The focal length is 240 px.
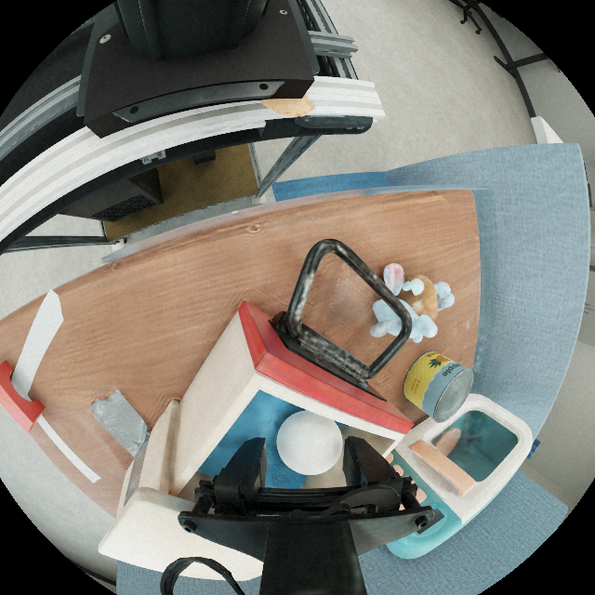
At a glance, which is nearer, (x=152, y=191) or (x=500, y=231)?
(x=500, y=231)

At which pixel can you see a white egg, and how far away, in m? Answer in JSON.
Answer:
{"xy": [310, 456], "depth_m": 0.114}

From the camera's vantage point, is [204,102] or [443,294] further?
[443,294]

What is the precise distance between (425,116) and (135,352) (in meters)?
1.480

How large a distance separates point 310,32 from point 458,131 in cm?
151.6

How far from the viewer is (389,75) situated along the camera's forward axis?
0.779m

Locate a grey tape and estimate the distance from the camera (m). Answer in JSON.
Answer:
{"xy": [121, 415], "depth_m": 0.145}

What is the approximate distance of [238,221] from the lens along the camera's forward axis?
5.96 inches

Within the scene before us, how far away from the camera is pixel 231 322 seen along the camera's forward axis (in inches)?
6.19

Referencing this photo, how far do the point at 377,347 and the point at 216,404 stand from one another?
0.157m

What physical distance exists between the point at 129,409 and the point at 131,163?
0.654ft

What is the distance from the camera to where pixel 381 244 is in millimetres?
186

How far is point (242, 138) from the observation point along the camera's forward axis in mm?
163

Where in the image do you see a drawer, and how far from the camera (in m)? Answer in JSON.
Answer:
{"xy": [346, 394], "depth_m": 0.100}

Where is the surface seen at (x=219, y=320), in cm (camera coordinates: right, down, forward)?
(-5.3, 1.6, 15.9)

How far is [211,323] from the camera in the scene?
0.516 feet

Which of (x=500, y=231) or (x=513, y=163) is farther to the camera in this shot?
(x=500, y=231)

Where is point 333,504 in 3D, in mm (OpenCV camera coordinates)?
(14, 80, 67)

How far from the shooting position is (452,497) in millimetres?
146

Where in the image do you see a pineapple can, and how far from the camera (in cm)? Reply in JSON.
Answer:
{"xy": [428, 379], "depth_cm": 20.4}

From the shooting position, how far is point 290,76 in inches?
4.08
